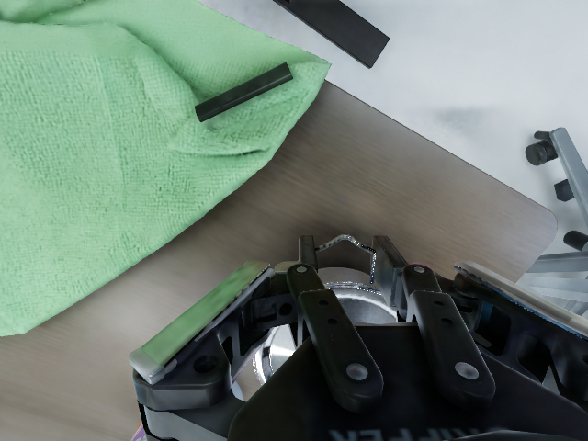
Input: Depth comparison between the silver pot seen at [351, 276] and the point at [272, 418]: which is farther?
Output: the silver pot seen at [351, 276]
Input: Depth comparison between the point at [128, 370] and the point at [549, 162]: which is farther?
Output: the point at [549, 162]
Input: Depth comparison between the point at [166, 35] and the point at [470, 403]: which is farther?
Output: the point at [166, 35]
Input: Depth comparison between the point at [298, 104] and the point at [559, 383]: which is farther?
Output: the point at [298, 104]
